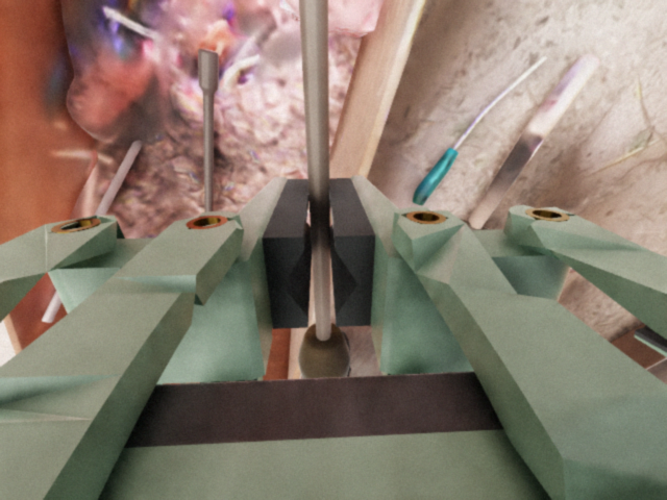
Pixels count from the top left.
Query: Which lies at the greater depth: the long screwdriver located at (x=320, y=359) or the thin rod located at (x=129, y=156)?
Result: thin rod
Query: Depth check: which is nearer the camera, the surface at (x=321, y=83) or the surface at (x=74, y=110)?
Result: surface at (x=321, y=83)
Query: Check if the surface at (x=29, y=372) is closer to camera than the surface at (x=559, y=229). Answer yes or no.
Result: Yes
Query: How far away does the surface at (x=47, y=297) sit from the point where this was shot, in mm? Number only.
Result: 297
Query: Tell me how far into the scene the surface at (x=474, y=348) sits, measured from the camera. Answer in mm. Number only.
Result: 25
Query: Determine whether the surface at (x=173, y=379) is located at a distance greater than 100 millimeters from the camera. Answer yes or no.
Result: No
